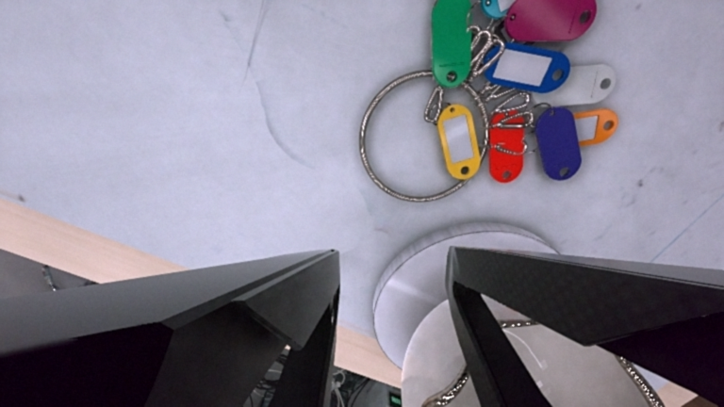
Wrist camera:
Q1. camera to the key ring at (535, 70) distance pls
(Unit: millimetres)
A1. 150 mm

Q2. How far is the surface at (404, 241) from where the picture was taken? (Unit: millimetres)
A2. 202 mm

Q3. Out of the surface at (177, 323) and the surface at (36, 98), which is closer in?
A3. the surface at (177, 323)

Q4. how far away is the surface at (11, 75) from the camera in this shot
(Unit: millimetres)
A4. 161 mm

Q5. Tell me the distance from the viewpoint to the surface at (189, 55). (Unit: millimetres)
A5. 156 mm

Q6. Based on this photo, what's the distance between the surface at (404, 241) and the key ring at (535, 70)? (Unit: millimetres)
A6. 137 mm

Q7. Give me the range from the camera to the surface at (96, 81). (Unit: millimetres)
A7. 162 mm

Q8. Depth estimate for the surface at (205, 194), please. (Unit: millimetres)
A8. 189 mm

